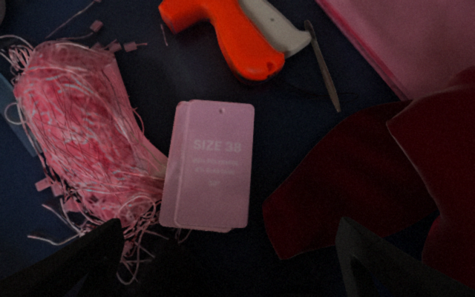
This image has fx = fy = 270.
**Question:** left/right distance from the fingertips to the spot at <30, 106>
Measure in cm. Round it.
**Answer:** Left by 15 centimeters.

**Question:** left/right distance from the fingertips to the spot at <430, 90>
Measure in cm. Round it.
**Answer:** Right by 16 centimeters.

**Question:** left/right distance from the fingertips to the spot at <458, 22>
Measure in cm. Round it.
**Answer:** Right by 20 centimeters.

**Question:** From the fingertips, how far forward (along the gripper axis) is the spot at <30, 106>, in cm? Round it.
**Answer:** 11 centimeters.

